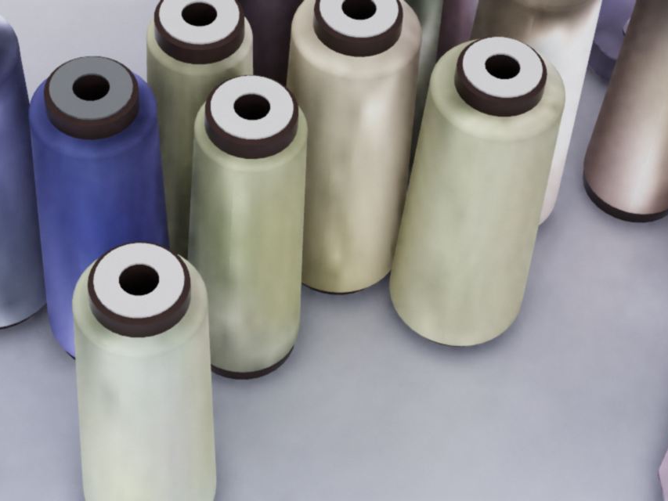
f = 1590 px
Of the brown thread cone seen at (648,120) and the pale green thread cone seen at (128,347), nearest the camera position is the pale green thread cone.
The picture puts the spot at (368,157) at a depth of 19.7 inches.
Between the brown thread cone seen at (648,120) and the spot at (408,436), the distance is 5.4 inches.
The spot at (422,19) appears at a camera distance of 20.4 inches.
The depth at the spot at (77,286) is 16.7 inches.
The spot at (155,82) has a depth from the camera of 18.9 inches.
